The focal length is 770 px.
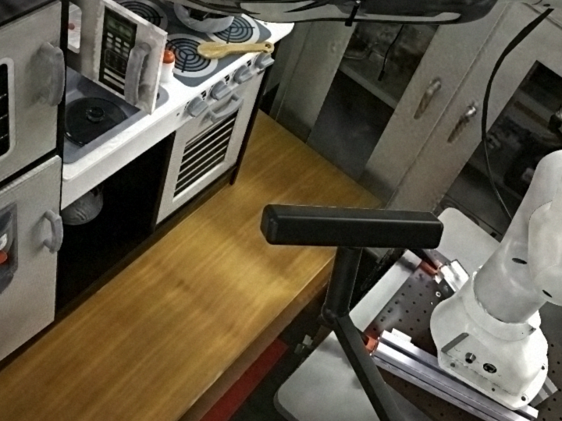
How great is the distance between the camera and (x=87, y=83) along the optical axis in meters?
1.477

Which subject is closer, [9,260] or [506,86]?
[9,260]

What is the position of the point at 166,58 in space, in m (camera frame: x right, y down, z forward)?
(-0.201, -0.268, 1.390)

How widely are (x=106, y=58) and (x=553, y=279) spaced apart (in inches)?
26.06

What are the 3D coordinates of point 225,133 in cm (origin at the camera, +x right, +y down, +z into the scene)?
(-12.5, -17.4, 176.9)

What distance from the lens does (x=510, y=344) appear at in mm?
1212

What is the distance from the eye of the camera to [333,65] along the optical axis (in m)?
2.072

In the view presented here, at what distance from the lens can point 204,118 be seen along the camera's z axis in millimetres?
1599

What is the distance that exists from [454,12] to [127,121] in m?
0.764

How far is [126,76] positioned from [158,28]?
7.9cm

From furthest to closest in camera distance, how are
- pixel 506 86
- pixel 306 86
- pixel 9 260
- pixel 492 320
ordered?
pixel 306 86 > pixel 506 86 > pixel 9 260 > pixel 492 320

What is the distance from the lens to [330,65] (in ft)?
6.826

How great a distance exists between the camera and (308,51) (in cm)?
209.8

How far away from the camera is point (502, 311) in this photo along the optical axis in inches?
45.95

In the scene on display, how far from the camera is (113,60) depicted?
1055 mm

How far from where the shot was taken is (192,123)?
1.564 metres

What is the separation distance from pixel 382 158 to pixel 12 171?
4.042ft

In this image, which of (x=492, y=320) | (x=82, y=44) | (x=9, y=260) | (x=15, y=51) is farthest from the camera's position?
(x=9, y=260)

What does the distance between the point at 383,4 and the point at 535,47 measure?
1104 mm

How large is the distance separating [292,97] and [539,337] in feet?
3.901

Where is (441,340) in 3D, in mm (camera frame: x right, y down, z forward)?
(270, 219, 1280)

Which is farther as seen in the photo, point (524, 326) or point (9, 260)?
point (9, 260)
